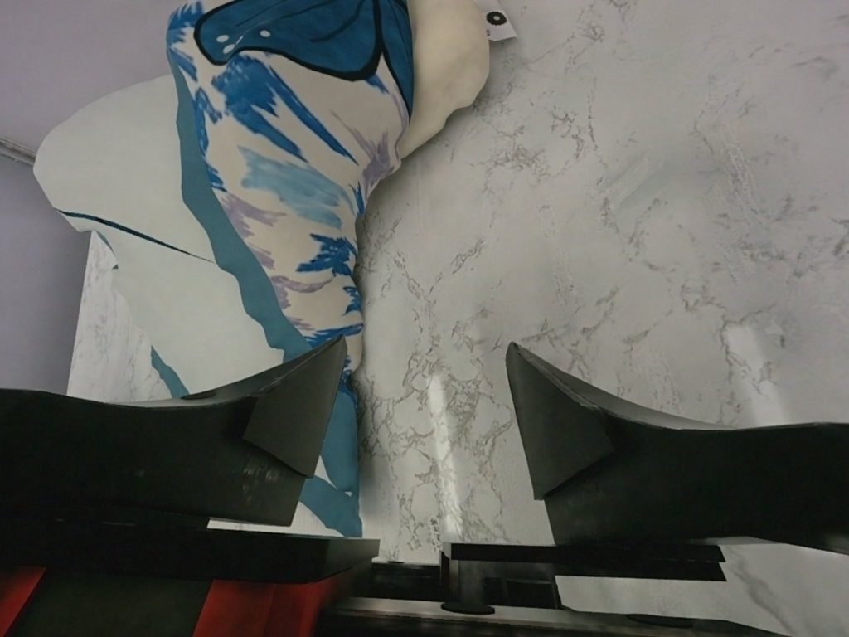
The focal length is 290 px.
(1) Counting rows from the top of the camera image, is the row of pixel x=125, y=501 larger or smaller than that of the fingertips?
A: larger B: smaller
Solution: A
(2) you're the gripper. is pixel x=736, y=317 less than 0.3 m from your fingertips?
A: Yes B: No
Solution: A
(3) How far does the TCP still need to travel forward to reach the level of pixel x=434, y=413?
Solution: 0.008 m
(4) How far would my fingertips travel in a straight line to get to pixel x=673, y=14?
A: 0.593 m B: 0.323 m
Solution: B
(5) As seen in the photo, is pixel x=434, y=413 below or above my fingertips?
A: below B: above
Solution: A
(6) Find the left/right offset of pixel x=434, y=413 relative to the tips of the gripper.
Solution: right: 0.008 m
